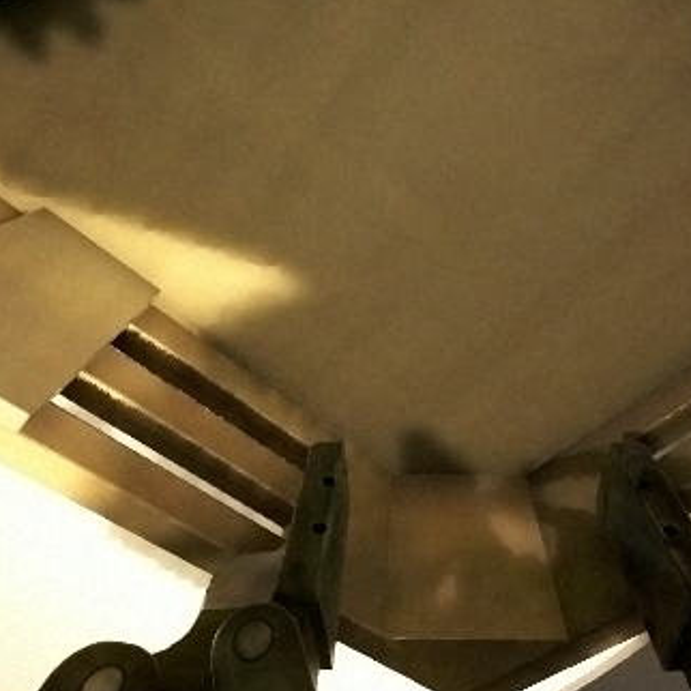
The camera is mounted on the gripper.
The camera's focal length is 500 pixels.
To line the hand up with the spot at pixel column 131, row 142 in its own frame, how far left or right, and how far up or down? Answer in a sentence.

Go 7 cm left and 7 cm up.

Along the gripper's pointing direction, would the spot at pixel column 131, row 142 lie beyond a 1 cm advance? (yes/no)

yes

